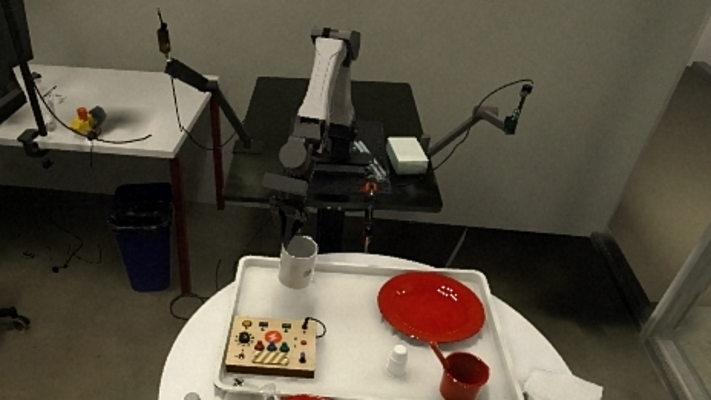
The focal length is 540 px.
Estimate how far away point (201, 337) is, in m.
1.275
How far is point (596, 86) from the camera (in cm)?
238.7
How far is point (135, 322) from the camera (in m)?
2.337
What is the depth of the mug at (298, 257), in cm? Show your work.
Actual size ≈ 12.4 cm
Edge pixels: (294, 289), (301, 236)
Size in the image = √((301 - 294)² + (289 - 236)²) = 53 px
Distance = focal length · actual size / size in the image = 540 · 12.4 / 53 = 126.3 cm
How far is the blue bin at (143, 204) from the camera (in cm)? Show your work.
Actual size ≈ 49.9 cm
Edge pixels: (139, 183), (139, 292)
Size in the image = 292 - 183 = 109 px
Distance = focal length · actual size / size in the image = 540 · 49.9 / 109 = 247.2 cm
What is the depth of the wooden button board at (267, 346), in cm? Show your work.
Actual size ≈ 19.1 cm
Edge pixels: (229, 343), (315, 350)
Size in the image = √((315 - 229)² + (350 - 343)²) = 86 px
Distance = focal length · actual size / size in the image = 540 · 19.1 / 86 = 119.9 cm
